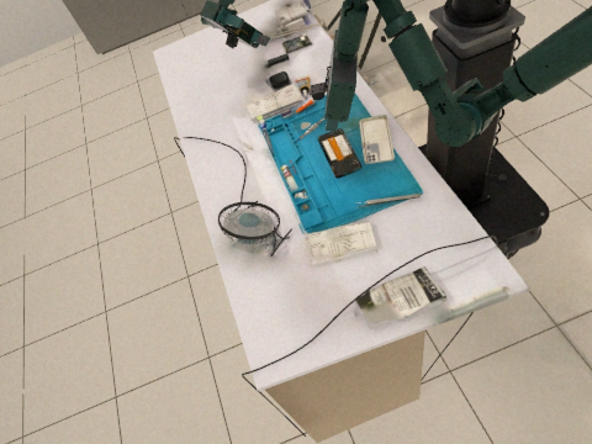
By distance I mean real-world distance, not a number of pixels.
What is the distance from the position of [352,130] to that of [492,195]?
563 millimetres

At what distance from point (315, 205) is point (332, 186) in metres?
0.075

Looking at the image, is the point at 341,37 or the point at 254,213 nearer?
the point at 341,37

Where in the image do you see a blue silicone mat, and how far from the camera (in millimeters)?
(316, 180), 1216 millimeters

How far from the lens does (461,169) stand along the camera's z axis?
135.6cm

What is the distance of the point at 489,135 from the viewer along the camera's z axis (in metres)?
1.272

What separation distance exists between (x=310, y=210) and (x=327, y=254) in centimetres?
14.8

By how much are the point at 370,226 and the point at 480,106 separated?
40.7 centimetres

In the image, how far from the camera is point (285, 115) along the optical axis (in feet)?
4.502

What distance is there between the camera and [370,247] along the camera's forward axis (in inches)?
41.78

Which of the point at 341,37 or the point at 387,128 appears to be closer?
the point at 341,37

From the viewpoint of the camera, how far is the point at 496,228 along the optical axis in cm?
145.4

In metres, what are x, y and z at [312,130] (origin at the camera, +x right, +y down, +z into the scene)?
(0.047, -0.265, 1.319)

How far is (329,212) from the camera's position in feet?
3.781

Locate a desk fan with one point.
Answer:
(248, 221)

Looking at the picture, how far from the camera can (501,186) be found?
1.535m

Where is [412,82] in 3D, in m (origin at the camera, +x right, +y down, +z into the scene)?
(0.190, -0.228, 0.754)

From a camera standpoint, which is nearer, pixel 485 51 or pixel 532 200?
pixel 485 51

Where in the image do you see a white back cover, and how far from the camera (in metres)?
(375, 128), 1.276 metres

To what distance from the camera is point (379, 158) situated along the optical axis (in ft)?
3.984
